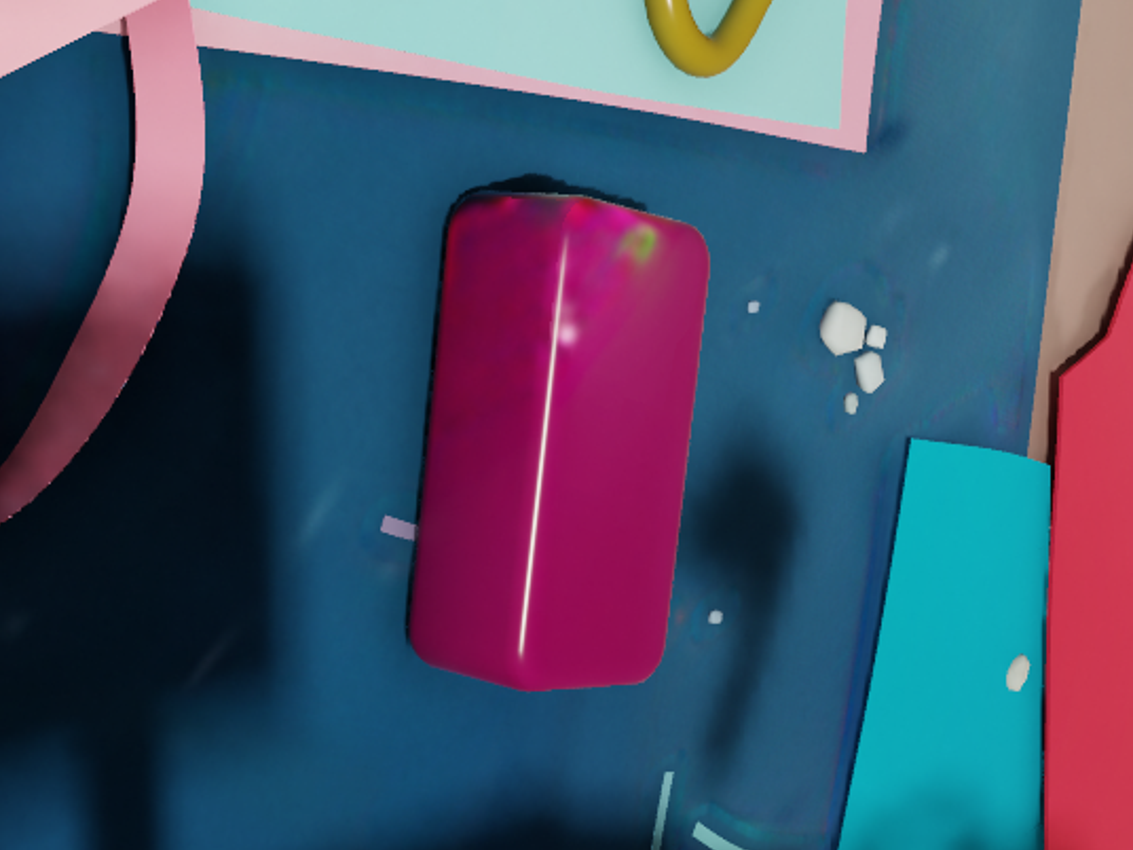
the magenta block measured width = 0.050 metres
physical length of the magenta block = 0.086 metres
distance from camera to the magenta block = 0.343 metres
